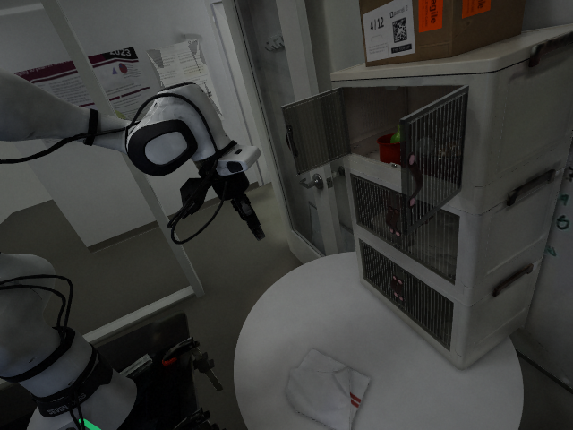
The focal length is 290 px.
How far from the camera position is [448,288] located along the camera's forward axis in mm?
735

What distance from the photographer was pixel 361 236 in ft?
3.426

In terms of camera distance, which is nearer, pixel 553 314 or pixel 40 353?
pixel 40 353

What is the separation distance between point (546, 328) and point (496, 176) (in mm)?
648

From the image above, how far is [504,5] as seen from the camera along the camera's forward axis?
0.561 metres

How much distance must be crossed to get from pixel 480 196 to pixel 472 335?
434 mm

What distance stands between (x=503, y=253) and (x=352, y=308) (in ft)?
1.877

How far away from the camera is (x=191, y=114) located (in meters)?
0.499

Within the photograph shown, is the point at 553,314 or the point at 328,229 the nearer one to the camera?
the point at 553,314

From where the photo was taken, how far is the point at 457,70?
0.490 metres

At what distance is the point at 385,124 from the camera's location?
972 mm

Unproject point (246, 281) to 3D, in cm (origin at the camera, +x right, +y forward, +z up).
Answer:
(-35.2, 251.8, -58.9)

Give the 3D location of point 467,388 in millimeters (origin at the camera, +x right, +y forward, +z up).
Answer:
(502, 789, -479)

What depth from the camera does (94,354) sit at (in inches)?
23.29

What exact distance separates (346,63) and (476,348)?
114.3 centimetres

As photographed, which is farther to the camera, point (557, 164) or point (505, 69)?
point (557, 164)

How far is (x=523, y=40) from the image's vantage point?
0.525 m

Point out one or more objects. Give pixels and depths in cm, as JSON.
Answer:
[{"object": "white storage cabinet", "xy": [513, 113], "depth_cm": 50.6}, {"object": "white cloth", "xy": [331, 383], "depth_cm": 87.4}]
